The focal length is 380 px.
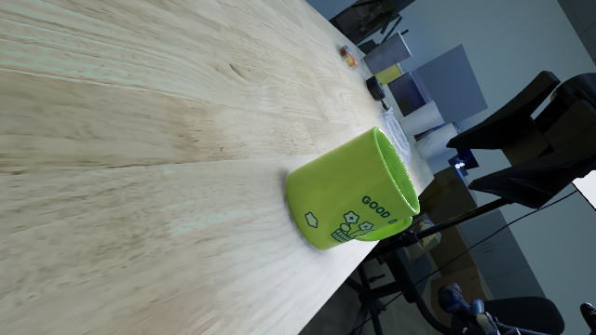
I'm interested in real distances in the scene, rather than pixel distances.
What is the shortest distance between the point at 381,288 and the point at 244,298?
5.824 ft

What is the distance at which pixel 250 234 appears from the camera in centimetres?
27.5

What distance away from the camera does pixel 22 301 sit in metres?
0.14

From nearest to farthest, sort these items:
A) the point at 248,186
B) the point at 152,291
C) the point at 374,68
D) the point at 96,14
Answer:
1. the point at 152,291
2. the point at 96,14
3. the point at 248,186
4. the point at 374,68

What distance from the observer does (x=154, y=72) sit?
0.871ft

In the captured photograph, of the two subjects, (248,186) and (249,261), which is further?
(248,186)

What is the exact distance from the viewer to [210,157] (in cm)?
27.7

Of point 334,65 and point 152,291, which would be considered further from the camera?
point 334,65

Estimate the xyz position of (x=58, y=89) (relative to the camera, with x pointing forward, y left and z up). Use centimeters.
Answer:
(19.2, 12.0, 3.9)

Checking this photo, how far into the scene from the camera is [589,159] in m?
0.35

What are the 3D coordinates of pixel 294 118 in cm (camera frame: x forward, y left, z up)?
(46.1, 0.4, 5.9)

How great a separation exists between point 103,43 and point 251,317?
0.634 feet

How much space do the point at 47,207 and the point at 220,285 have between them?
0.10 m

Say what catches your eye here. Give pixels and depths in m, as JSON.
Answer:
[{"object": "tall white tumbler", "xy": [429, 150], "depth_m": 1.370}, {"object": "white cup", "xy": [423, 120], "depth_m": 1.262}, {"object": "tall grey cup", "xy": [394, 47], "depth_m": 1.115}, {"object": "green mug", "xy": [337, 195], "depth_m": 0.318}]

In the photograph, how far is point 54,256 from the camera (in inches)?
6.07

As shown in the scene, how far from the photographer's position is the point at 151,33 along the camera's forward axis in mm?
284

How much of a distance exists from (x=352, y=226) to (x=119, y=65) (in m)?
0.21

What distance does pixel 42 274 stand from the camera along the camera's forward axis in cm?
14.7
